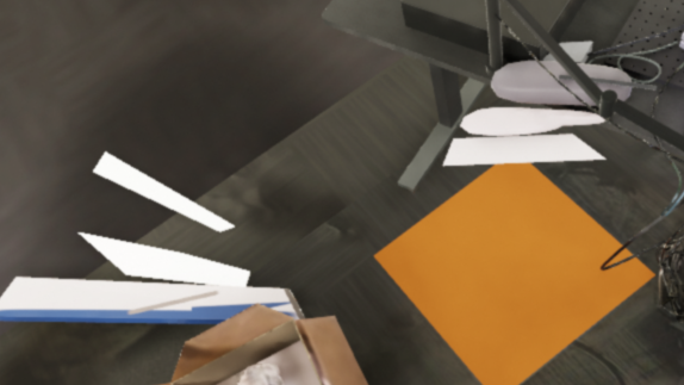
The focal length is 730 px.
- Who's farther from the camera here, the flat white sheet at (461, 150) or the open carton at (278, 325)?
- the open carton
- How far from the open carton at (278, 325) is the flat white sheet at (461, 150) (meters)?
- 0.8 m
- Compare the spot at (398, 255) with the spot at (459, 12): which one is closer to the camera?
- the spot at (459, 12)
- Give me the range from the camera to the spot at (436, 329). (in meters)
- 2.3 m
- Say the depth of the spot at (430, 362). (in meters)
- 2.2 m
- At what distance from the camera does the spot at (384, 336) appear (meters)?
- 2.3 m
